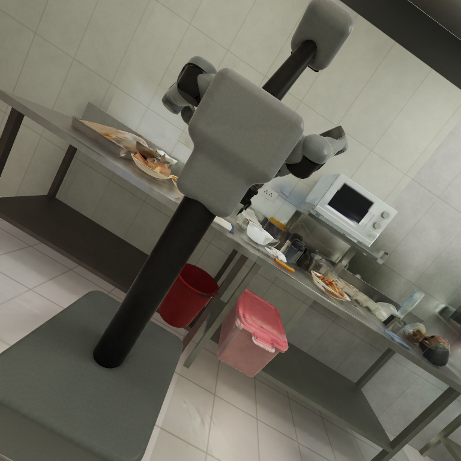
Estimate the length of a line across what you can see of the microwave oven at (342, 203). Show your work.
True span ≈ 49.2 cm
Endpoints: (315, 185), (382, 231)
Apparent span = √((382 − 315)² + (231 − 185)²) = 81 px
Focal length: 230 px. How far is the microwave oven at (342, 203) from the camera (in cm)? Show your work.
Depth = focal length × true span ÷ apparent span = 230 × 49.2 ÷ 81 = 139.7 cm
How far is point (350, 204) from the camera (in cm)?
133.8
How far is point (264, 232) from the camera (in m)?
1.55
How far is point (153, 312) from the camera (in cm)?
86.4
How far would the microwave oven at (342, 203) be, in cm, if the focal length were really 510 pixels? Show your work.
Depth = focal length × true span ÷ apparent span = 510 × 49.2 ÷ 81 = 309.8 cm
